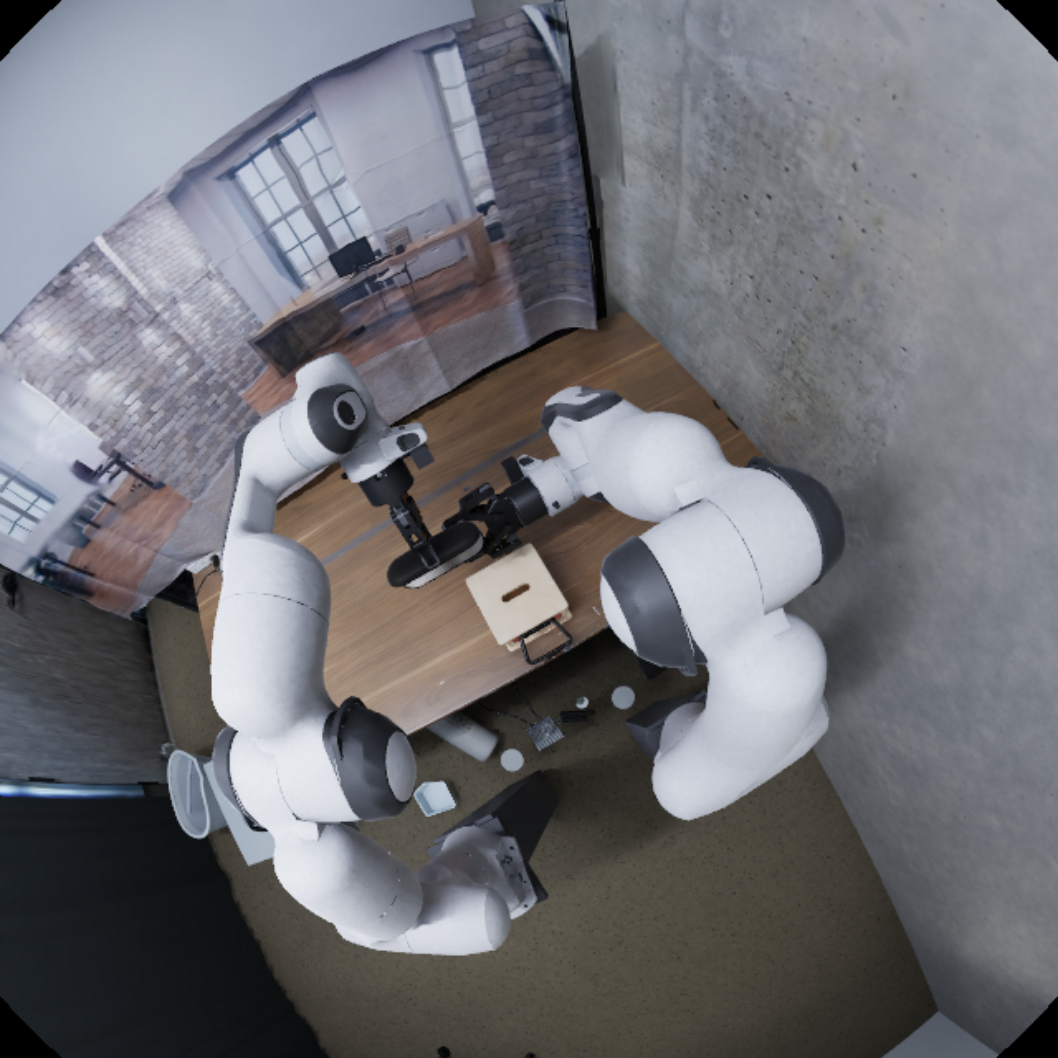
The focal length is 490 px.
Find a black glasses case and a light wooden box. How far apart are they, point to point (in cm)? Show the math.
Black glasses case: at (467, 536), depth ~ 72.4 cm
Light wooden box: at (485, 584), depth ~ 93.1 cm
Difference in the image plane ~ 9.6 cm
Depth difference = 93.1 - 72.4 = 20.7 cm
Distance = sqrt(difference in the image plane**2 + depth difference**2) = sqrt(9.6**2 + 20.7**2) = 22.8 cm
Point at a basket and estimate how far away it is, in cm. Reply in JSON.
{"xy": [197, 814], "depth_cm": 152.2}
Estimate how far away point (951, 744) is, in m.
0.723
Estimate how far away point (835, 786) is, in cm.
142.1
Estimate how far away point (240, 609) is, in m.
0.356
